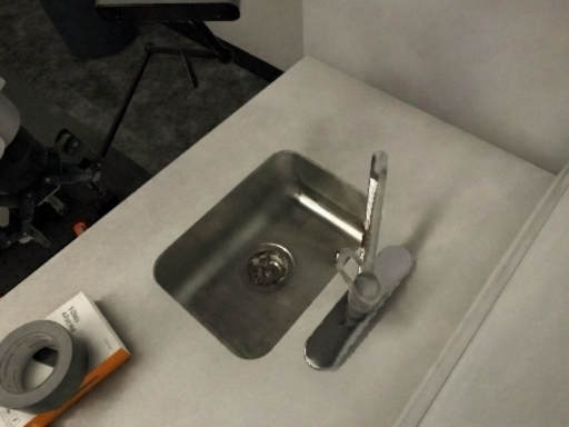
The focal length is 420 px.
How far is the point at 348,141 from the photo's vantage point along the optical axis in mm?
884

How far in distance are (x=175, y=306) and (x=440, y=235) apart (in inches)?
18.76

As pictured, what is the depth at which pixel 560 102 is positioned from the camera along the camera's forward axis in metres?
0.71

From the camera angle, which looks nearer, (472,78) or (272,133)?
(472,78)

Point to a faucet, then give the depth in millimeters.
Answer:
(387, 264), 707 millimeters

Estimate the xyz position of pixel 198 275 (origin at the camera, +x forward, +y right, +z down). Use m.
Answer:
(0.892, -0.182, 0.130)

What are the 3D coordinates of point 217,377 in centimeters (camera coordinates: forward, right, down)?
(63.7, -10.1, 24.7)

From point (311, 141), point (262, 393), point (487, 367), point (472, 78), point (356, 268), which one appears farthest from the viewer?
point (311, 141)

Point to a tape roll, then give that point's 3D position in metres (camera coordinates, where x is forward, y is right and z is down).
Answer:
(11, 361), at (0.593, -0.383, 0.208)

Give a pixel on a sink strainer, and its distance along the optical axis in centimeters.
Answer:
[262,264], 93.9 centimeters

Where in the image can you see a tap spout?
[368, 247]

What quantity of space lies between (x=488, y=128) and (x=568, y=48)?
0.21 metres

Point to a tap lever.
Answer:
(363,284)

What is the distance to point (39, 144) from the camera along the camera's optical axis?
452 millimetres

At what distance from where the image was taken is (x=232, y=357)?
2.139 ft

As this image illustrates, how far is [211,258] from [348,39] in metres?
0.56

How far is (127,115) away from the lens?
2.23 m

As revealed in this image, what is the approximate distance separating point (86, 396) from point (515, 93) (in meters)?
0.87

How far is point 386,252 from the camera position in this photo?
72.2 centimetres

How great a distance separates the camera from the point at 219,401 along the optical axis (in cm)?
61.8

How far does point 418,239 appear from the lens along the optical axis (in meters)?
0.75

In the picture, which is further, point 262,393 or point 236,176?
point 236,176
